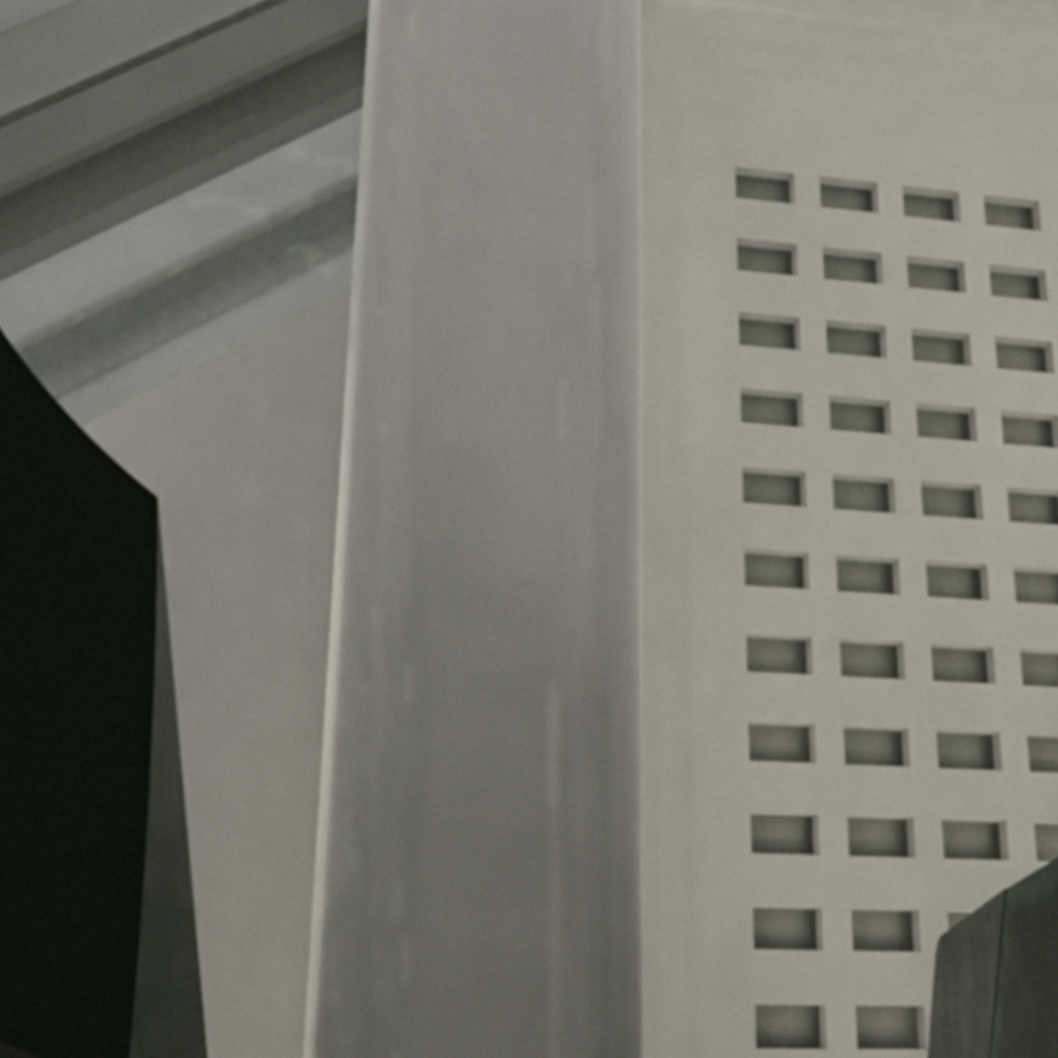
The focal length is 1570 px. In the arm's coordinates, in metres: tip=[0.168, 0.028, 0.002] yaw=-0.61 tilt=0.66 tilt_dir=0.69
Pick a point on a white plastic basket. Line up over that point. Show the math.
White plastic basket: pixel (668, 46)
Going straight down, the gripper lands at: (381, 942)
Error right in the image: about 0.035 m
Error up in the image: about 0.124 m
Image right, in the arm's axes = (cos(yaw), sin(yaw)) = (cos(-0.61), sin(-0.61)) = (0.820, -0.573)
Image up, in the arm's axes = (-sin(yaw), cos(yaw)) = (0.573, 0.820)
Move = error right * image right + error up * image up = 0.035 * (0.820, -0.573) + 0.124 * (0.573, 0.820) = (0.100, 0.082) m
Target = tip + move = (0.168, 0.028) + (0.100, 0.082) = (0.268, 0.110) m
Length of the move = sqrt(0.100^2 + 0.082^2) = 0.129 m
Lined up before moving (within 0.02 m)? 0.129 >= 0.02, so no
